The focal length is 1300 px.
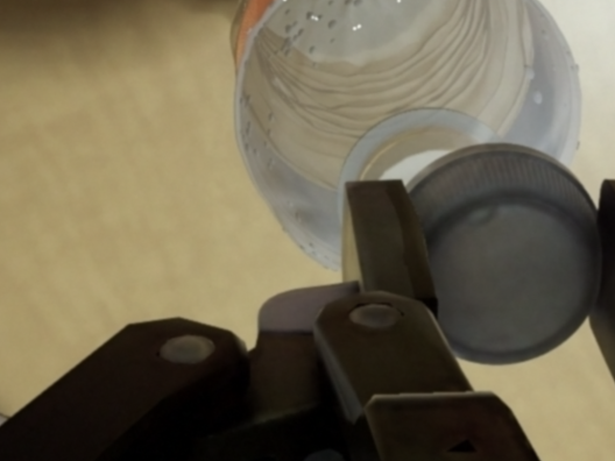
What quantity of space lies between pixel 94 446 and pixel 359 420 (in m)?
0.022

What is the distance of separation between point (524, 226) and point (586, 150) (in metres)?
0.256

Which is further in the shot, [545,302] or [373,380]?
[545,302]

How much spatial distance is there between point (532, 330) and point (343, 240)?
28 millimetres

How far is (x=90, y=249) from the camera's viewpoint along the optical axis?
16.56 inches

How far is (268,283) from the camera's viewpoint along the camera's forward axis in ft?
1.404

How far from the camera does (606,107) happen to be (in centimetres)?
40.8

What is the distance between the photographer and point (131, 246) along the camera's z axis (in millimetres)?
421

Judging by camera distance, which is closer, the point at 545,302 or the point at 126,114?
the point at 545,302

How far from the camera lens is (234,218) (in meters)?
0.418

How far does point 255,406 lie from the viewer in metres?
0.122

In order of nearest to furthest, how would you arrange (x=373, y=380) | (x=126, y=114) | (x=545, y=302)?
1. (x=373, y=380)
2. (x=545, y=302)
3. (x=126, y=114)

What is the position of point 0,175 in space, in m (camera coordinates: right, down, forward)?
(-0.097, -0.017, 0.409)

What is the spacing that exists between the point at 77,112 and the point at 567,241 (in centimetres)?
26.0

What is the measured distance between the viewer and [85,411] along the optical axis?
11.0 cm

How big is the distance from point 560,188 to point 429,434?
75mm

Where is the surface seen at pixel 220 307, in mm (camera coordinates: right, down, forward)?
(-29, 26, 431)

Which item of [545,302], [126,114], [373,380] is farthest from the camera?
[126,114]

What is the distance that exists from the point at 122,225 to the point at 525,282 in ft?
0.865

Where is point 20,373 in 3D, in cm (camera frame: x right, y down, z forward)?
(-9.7, 4.8, 43.8)

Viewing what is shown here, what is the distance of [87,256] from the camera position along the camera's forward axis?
422 millimetres

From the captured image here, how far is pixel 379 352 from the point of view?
4.72 inches
